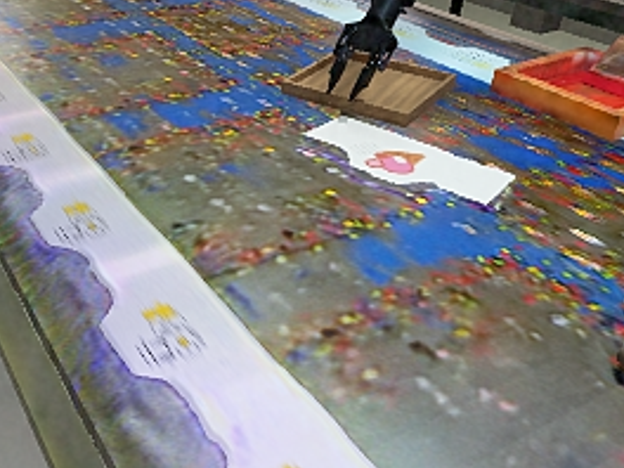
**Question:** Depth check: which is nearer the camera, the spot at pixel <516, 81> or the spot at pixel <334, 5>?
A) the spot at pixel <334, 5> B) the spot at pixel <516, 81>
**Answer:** B

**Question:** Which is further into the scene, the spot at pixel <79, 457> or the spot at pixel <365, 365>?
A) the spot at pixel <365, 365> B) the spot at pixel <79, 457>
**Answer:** A

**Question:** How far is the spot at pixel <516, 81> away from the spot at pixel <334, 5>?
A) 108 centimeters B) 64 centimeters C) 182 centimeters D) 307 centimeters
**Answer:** B

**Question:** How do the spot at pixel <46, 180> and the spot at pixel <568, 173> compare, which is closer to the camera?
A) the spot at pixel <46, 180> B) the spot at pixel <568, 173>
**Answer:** A

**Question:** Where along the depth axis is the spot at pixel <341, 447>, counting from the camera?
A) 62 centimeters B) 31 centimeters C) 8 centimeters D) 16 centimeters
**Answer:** A

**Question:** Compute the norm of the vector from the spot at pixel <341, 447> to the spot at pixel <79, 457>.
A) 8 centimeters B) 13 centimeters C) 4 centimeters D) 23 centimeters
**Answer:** D

